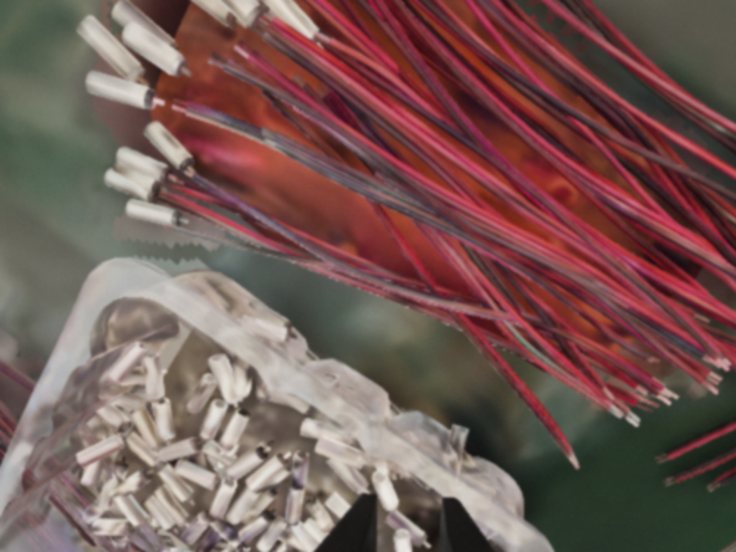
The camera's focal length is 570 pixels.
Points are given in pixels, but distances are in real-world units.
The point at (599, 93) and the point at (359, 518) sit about 106 mm from each other.
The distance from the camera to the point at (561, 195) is 142 mm.
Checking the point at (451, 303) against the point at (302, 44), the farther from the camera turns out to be the point at (451, 303).
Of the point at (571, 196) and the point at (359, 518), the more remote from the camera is the point at (571, 196).
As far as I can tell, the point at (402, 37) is 127 mm from the camera.
